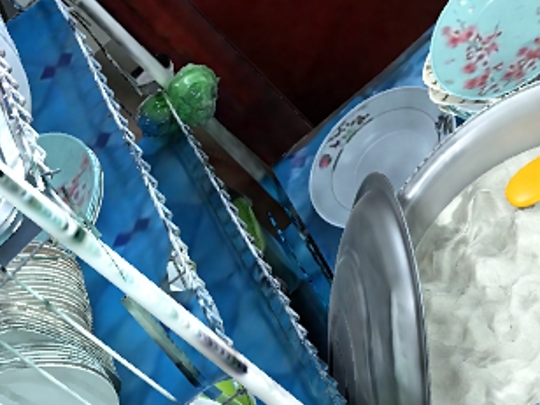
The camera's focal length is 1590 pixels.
Find the difference in distance from the camera, the large silver rice pot at 504,127 versus the point at 137,383.

The distance from the camera to the large silver rice pot at 504,127 exceeds that to the point at 137,383 by 0.31 m.

What distance is the point at 249,230 from the camera at?

The z-distance from the camera to the point at 249,230 is 2.25 m.

how far away is the point at 265,246 from the large silver rice pot at 504,127

The straight-line distance between the large silver rice pot at 504,127 and the point at 265,246 is 0.48 m.

In this picture, how far from the camera is the point at 265,246?

From the viewpoint of this photo, the point at 265,246 is 2.22 m away.

Please tell me whether the point at 497,25 or the point at 116,384 is farther from the camera.

Depth comparison of the point at 497,25 and the point at 116,384: the farther is the point at 497,25.

